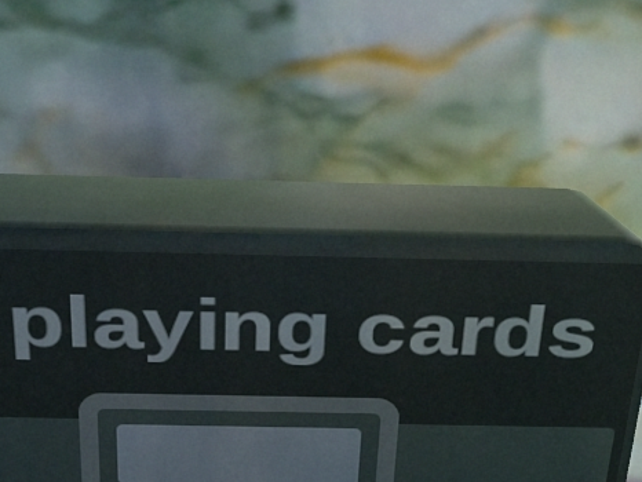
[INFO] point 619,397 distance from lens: 8 centimetres
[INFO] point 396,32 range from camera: 14 centimetres
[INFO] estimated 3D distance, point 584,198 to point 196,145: 8 centimetres
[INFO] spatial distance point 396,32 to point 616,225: 8 centimetres
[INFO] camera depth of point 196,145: 15 centimetres
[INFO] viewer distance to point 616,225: 8 centimetres
